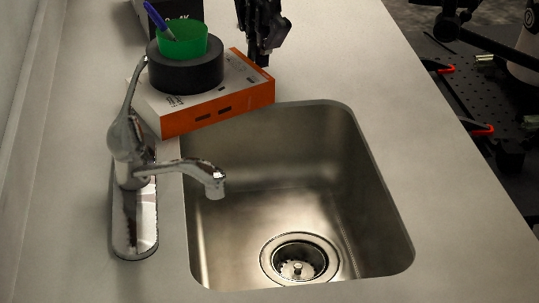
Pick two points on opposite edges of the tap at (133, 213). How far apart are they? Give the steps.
Actual span ≈ 5.7 cm
Endpoints: (112, 213), (157, 213)
Span in pixels = 157 − 112 = 45 px
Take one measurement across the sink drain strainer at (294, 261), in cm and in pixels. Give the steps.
Actual span ≈ 7.9 cm
Endpoints: (271, 261), (325, 261)
Span in pixels = 325 − 271 = 54 px
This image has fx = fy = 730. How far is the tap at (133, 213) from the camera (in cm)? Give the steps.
Depth = focal length × actual span ÷ span in pixels = 730 × 5.7 ÷ 45 = 92.5 cm
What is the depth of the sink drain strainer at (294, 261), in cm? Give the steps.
Depth = focal length × actual span ÷ span in pixels = 730 × 7.9 ÷ 54 = 106.8 cm
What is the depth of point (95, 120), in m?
1.104
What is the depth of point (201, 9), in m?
1.301
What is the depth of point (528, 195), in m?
1.115
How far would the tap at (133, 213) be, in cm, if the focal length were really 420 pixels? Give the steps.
Depth = focal length × actual span ÷ span in pixels = 420 × 5.7 ÷ 45 = 53.2 cm
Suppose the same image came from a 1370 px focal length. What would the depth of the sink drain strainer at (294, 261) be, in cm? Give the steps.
Depth = focal length × actual span ÷ span in pixels = 1370 × 7.9 ÷ 54 = 200.4 cm
